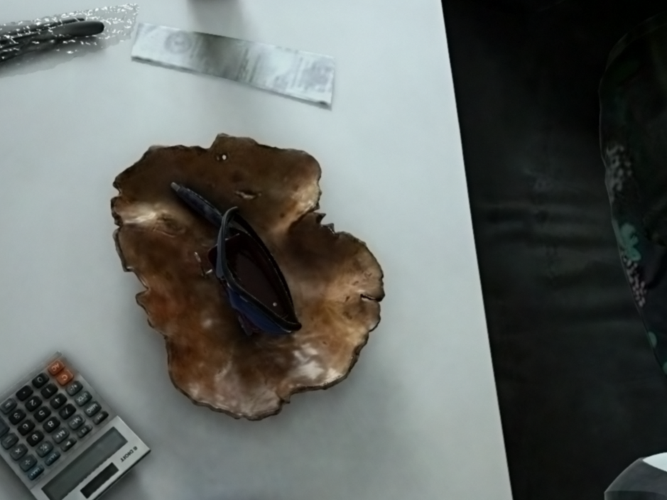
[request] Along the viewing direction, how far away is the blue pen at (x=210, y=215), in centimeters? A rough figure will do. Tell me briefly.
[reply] Somewhere near 79 centimeters.
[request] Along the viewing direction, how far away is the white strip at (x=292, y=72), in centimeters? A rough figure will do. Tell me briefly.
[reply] Somewhere near 94 centimeters.
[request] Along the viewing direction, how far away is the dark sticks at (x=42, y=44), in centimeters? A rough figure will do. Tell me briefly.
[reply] Somewhere near 89 centimeters.
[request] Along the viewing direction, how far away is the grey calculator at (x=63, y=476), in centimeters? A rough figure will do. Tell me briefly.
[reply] Somewhere near 67 centimeters.
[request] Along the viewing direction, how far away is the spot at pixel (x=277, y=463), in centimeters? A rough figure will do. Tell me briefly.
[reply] Somewhere near 72 centimeters.
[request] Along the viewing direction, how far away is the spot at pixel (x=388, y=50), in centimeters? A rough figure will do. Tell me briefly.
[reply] Somewhere near 97 centimeters.
